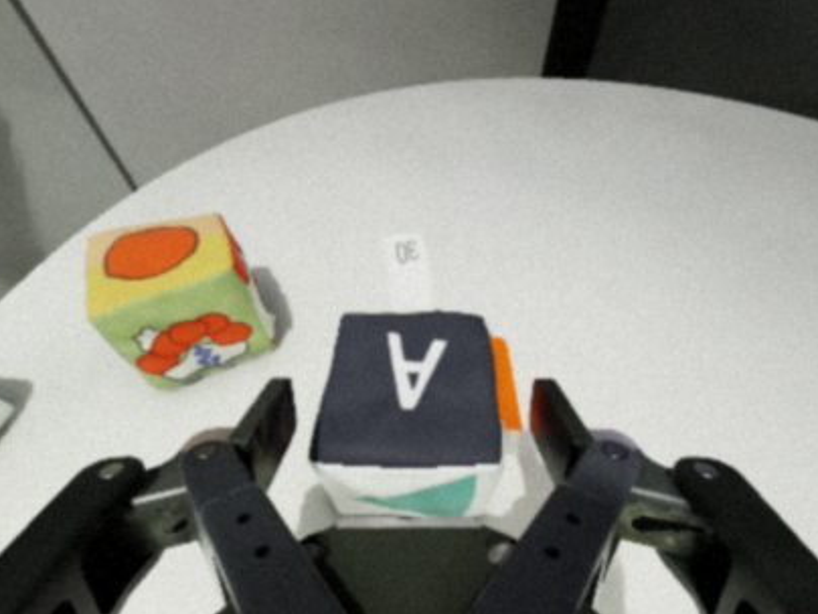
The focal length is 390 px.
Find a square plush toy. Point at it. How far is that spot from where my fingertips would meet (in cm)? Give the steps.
Where the fingertips would meet: at (413, 383), depth ≈ 15.3 cm
Square plush toy: at (450, 379), depth ≈ 16.5 cm
Forward = object depth - fingertip depth = 16.5 - 15.3 = 1.2 cm
Right of the fingertips ≈ 1.6 cm
Down from the fingertips ≈ 0.1 cm
Straight-line distance = √(forward² + right² + down²) = √(1.2² + 1.6² + 0.1²) = 2.0 cm
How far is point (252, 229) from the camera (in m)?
0.36
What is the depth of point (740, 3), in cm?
66.3
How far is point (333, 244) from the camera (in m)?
0.35
